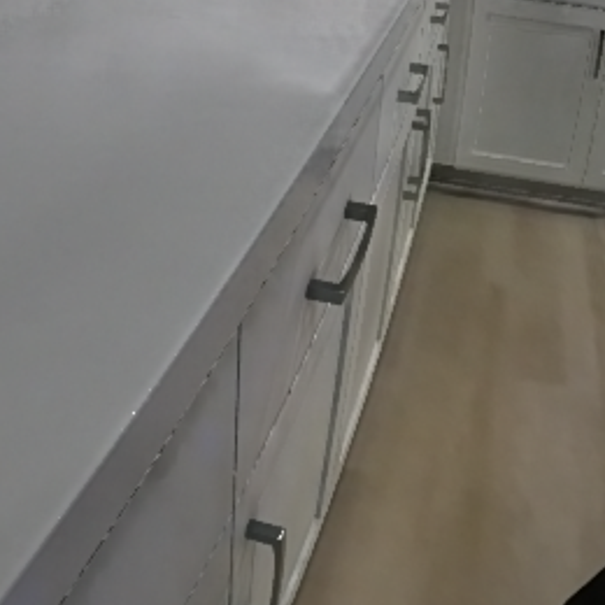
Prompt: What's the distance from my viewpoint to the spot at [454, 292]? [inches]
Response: 77.0 inches

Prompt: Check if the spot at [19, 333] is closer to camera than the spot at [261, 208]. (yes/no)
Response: yes

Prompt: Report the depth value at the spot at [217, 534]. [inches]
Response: 18.3 inches

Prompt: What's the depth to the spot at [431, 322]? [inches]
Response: 72.6 inches

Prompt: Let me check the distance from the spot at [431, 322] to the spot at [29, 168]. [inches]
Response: 61.0 inches

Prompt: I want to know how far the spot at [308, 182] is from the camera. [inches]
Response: 16.5 inches

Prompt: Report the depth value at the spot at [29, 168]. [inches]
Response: 14.8 inches

